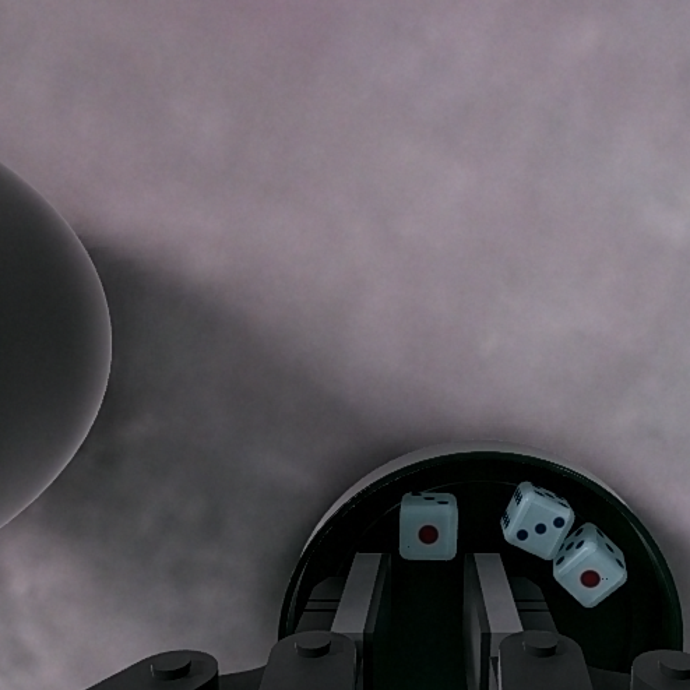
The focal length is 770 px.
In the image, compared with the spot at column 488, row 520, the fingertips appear lower.
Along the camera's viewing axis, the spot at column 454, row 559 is 16 cm out.
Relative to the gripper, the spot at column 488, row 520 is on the right.
